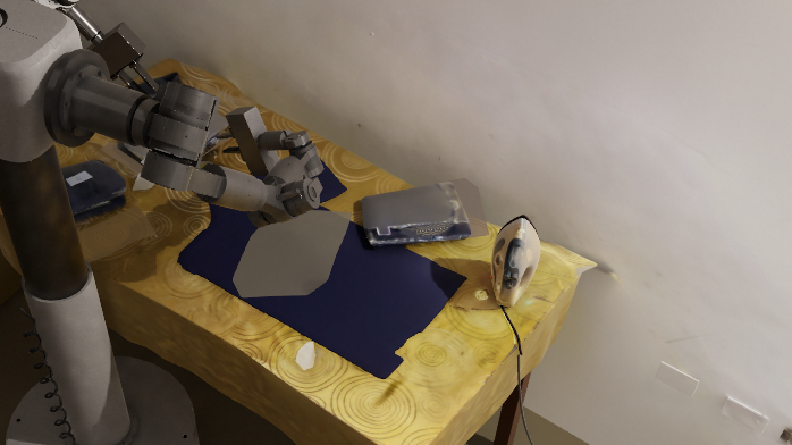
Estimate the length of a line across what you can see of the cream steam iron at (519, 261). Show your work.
Real span: about 10.8 cm
Edges: (491, 261), (538, 261)
Span in pixels = 538 - 491 = 47 px
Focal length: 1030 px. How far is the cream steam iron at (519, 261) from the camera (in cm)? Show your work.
Distance from the camera = focal length * real span / span in pixels = 1030 * 10.8 / 47 = 236.7 cm
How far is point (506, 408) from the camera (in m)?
2.904
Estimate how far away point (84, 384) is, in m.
2.530
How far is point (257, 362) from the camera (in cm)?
230.0
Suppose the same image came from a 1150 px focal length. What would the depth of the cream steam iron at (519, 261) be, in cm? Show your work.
Distance from the camera = focal length * real span / span in pixels = 1150 * 10.8 / 47 = 264.3 cm
